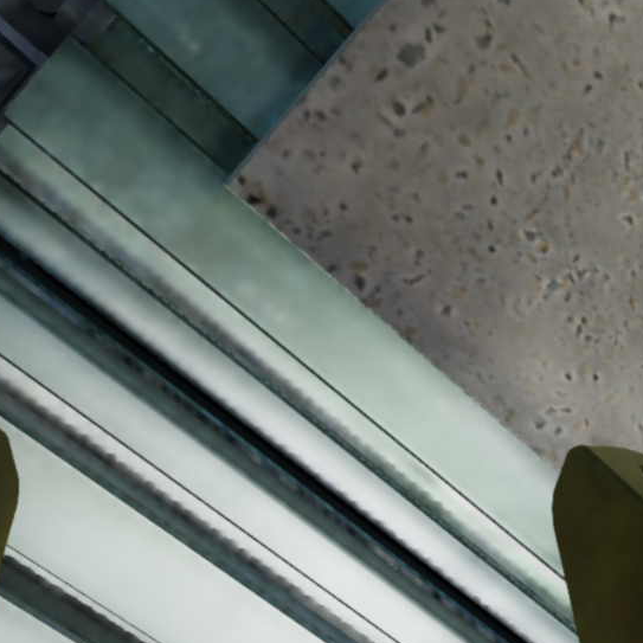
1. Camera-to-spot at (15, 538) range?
138 mm
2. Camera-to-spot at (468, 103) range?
137 mm
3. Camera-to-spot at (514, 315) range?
147 mm
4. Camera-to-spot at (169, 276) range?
160 mm
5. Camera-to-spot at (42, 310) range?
134 mm
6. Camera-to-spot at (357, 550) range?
155 mm
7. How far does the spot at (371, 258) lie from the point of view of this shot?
139 mm
